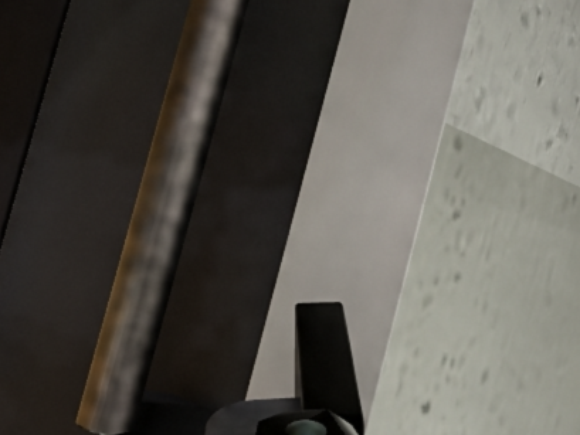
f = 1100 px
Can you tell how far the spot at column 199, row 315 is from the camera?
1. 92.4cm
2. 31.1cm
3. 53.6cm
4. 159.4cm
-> 2
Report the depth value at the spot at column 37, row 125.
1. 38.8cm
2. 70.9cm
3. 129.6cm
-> 1
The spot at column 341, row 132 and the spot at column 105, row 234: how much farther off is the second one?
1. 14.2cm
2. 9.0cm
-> 2
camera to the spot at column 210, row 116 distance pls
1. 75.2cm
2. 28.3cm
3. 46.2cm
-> 2
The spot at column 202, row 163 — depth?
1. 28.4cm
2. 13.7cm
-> 1
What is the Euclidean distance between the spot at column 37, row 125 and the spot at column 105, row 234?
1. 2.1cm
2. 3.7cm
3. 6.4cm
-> 3
